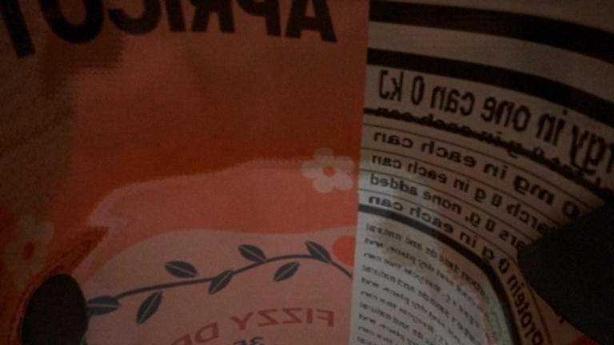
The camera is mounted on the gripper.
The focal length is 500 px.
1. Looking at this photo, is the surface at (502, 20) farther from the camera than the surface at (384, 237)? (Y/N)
N
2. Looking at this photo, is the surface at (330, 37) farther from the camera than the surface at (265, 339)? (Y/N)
N
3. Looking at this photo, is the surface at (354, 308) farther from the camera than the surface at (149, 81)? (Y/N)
Y
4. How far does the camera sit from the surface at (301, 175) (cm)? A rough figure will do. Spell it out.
Eight centimetres
